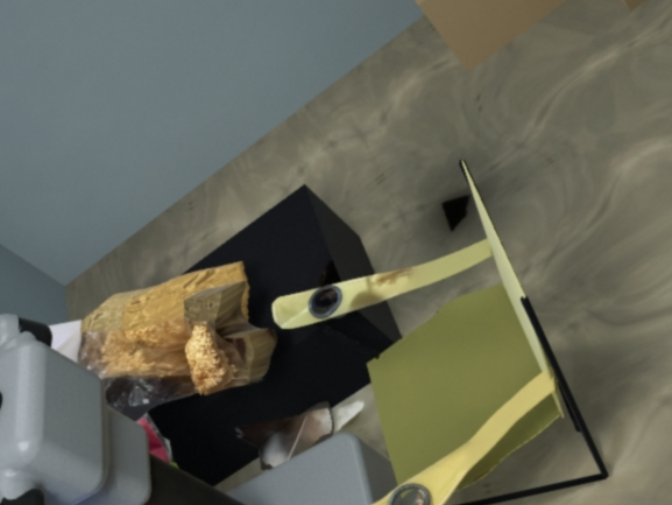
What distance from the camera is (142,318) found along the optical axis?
2721 millimetres

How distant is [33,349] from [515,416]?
39.17 inches

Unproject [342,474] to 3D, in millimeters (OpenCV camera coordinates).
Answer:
(18, 559, 2559)

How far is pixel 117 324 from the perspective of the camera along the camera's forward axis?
275.3 cm

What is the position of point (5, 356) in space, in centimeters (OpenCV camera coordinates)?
(-65.3, 20.5, 199.5)

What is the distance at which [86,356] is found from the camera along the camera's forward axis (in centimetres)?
270.7

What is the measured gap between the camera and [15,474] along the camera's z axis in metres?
1.848

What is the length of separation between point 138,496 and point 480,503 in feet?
2.590

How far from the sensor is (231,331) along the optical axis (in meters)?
2.586

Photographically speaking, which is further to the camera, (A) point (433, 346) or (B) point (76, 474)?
(A) point (433, 346)

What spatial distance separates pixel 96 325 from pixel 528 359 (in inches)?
46.25

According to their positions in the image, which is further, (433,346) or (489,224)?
(433,346)

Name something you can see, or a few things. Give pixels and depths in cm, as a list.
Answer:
- camping chair [465, 356]: 253.6 cm

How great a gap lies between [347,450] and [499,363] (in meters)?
0.449

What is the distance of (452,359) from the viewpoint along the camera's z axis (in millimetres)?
2547

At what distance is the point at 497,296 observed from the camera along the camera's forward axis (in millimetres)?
2510

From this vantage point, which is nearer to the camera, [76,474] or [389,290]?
[76,474]

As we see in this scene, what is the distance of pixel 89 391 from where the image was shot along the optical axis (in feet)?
6.725
